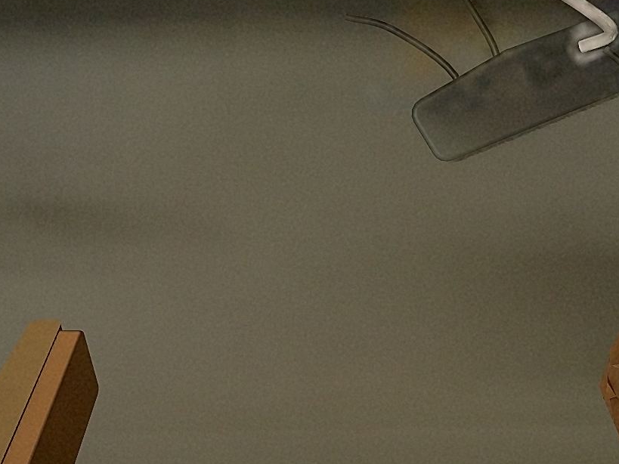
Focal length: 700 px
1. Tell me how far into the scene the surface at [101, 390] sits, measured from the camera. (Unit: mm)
582 mm
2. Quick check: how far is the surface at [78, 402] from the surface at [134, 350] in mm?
503 mm
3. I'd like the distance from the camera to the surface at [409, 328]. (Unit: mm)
565 mm
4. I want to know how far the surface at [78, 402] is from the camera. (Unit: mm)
93 mm
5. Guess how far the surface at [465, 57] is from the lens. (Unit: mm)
545 mm
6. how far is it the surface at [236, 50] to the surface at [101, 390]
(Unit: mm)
298 mm
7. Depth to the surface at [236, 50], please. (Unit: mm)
552 mm
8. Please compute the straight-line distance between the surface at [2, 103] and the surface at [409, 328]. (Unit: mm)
371 mm
